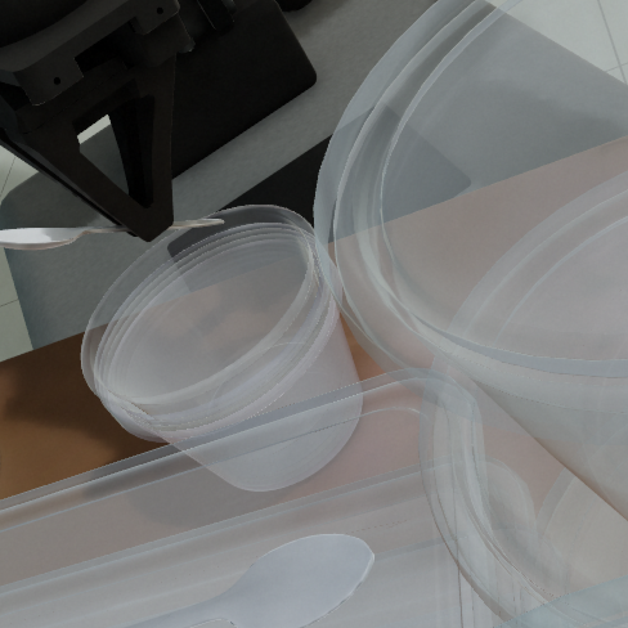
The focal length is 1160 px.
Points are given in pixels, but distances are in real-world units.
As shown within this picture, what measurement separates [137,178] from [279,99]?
497 mm

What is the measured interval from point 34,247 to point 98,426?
202mm

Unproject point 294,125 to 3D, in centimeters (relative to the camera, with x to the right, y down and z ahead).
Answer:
(-1.6, -15.1, 93.1)

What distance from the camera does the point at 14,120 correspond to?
1.343 ft

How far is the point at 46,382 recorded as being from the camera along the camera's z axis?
677 mm

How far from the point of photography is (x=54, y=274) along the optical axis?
0.941 metres

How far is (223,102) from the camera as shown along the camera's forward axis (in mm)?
940

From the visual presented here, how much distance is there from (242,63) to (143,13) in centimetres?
54.1

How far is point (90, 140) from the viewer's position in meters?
1.085

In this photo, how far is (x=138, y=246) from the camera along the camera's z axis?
91.1cm

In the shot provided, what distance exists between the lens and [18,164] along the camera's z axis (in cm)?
160.6

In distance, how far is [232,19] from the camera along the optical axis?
2.980 feet

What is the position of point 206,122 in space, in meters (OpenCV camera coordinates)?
(-0.087, -0.155, 0.944)

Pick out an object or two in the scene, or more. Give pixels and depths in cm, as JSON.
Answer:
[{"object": "white plastic spoon", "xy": [30, 236], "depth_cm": 45.7}]
